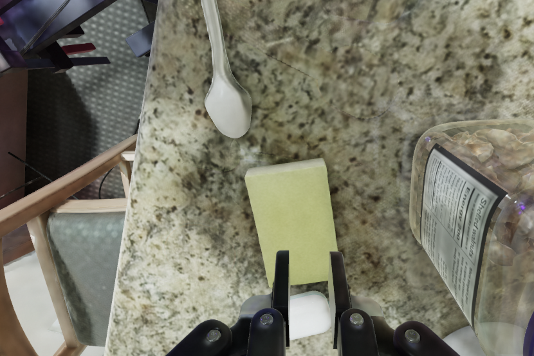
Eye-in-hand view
1. Check whether the white spoon at <230, 121> lies right of the TCP.
nope
2. wrist view, how much up or down to line the jaws with the white spoon at <230, 121> in cm?
up by 5.1 cm
3. How far must the fingertips go to be at point <293, 60> in cm?
approximately 15.5 cm
